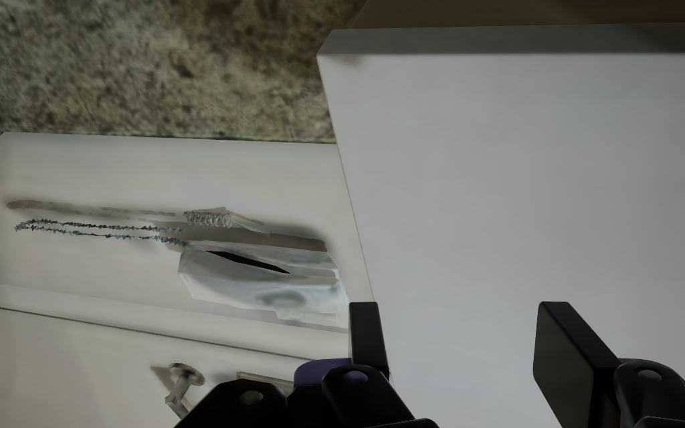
Depth check: is the spot at pixel 223,401 in front of the spot at pixel 243,295 from the camera's point of view? Format: JSON Answer: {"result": true}
Range to the spot at pixel 85,323? Report lengths in m. Round it. Format: JSON Answer: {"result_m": 1.10}
In this picture, how far from the camera is the spot at pixel 31,266? Report lengths in m. Round it. Format: JSON Answer: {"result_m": 1.04}
